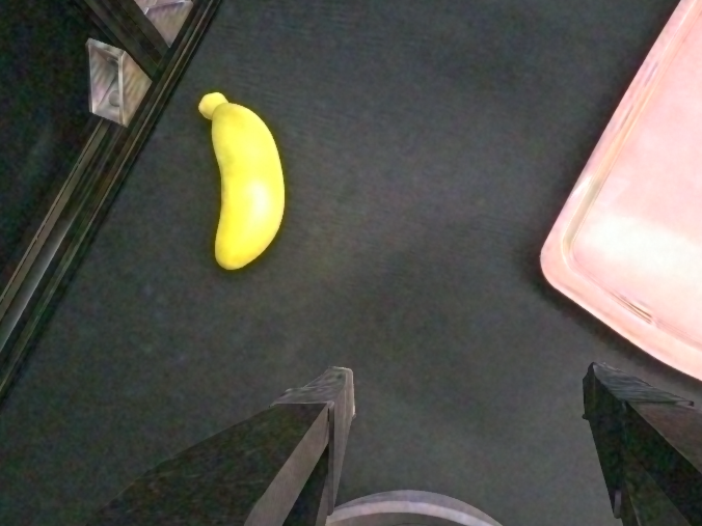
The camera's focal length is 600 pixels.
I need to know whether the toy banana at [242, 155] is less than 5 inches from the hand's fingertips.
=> no
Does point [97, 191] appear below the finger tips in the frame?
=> no
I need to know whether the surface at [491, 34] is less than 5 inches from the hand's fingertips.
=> no
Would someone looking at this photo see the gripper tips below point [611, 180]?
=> yes
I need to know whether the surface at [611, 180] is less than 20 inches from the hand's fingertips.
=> yes
